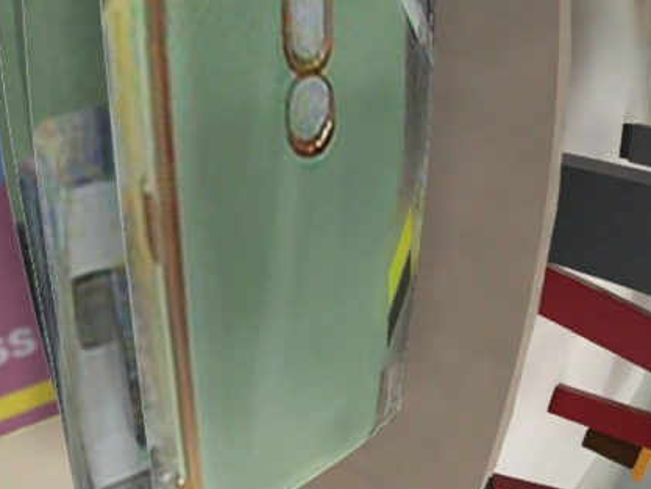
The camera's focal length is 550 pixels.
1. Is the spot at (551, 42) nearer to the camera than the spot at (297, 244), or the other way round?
spot at (297, 244)
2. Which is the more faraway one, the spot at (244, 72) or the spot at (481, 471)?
spot at (481, 471)
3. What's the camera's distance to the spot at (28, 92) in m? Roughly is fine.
0.09
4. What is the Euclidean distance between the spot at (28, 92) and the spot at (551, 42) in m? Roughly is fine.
0.14
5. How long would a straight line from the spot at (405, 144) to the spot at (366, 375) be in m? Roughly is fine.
0.07
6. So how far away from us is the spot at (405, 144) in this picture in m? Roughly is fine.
0.15
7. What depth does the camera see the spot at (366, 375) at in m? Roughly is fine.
0.17
